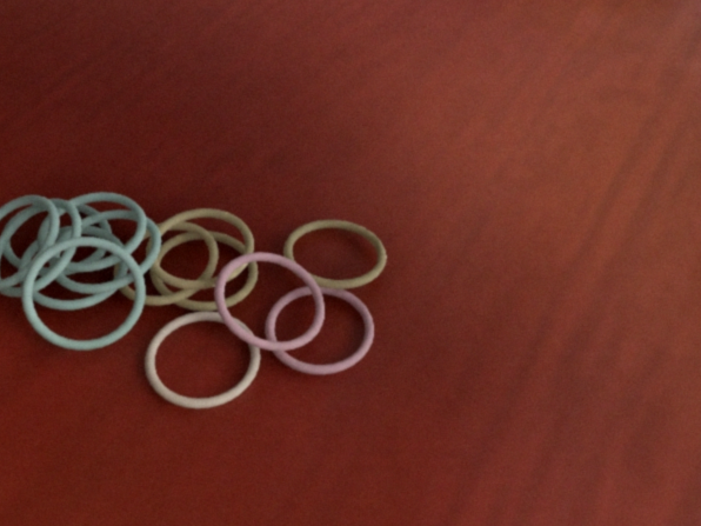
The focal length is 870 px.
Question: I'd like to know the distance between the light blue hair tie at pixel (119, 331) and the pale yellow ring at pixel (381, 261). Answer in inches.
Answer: approx. 2.0 inches

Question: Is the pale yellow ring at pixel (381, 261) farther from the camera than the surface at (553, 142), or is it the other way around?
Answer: the surface at (553, 142)

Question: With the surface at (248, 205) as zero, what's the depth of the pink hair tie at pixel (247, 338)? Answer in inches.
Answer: approx. -1.2 inches

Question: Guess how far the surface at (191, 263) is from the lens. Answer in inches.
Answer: approx. 6.7 inches

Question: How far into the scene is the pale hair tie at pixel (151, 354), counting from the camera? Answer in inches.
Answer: approx. 6.0 inches

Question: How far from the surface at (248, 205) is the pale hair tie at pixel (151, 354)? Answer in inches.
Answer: approx. 1.7 inches

